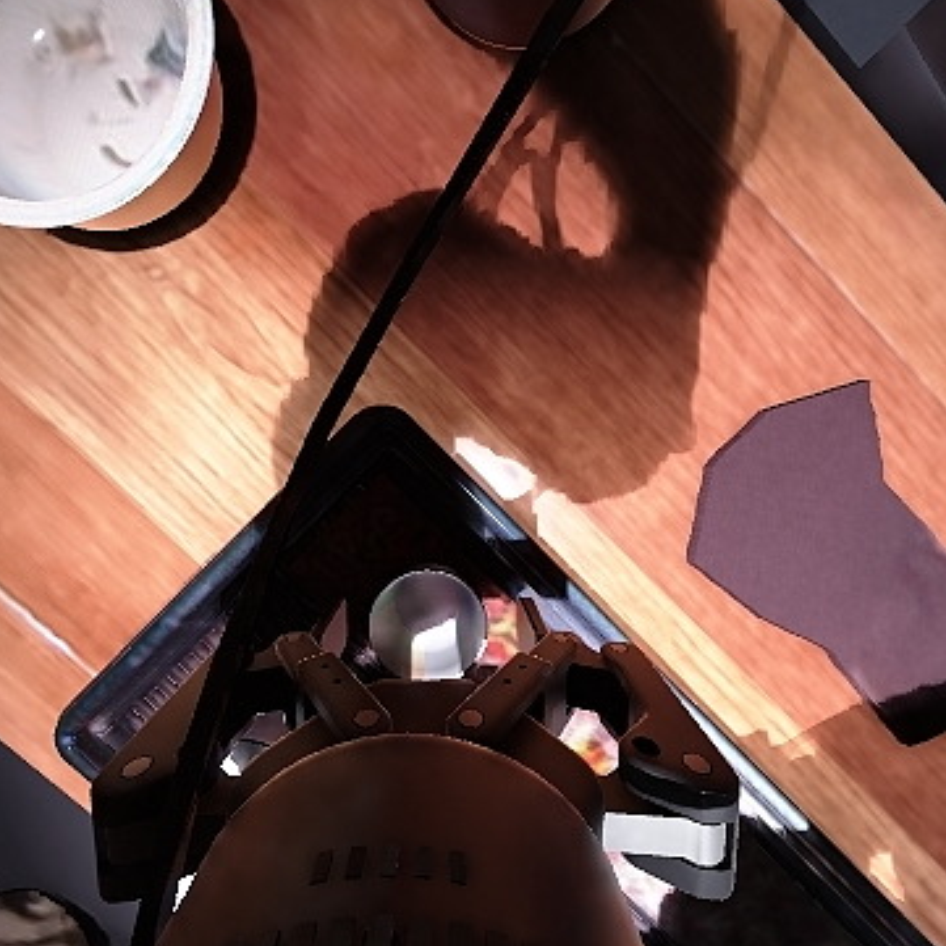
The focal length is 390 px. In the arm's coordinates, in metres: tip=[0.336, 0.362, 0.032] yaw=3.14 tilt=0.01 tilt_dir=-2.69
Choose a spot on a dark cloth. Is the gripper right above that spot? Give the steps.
Dark cloth: pixel (824, 575)
Where the gripper would land: (433, 596)
Error right in the image ≈ 0.256 m
Error up in the image ≈ -0.007 m (measured parallel to the ground, though from here the point appears above the landing spot)
Image right, in the arm's axes = (cos(yaw), sin(yaw)) = (cos(3.14), sin(3.14)) = (-1.000, 0.002)
Image up, in the arm's axes = (-sin(yaw), cos(yaw)) = (-0.002, -1.000)
Move = error right · image right + error up · image up = 0.256 · (-1.000, 0.002) + (-0.007) · (-0.002, -1.000) = (-0.256, 0.008) m
Goal = tip + move = (0.336, 0.362) + (-0.256, 0.008) = (0.080, 0.370) m
Distance to move = √((-0.256)² + 0.008²) = 0.256 m
Lined up (within 0.02 m)? 0.256 ≥ 0.02, so no
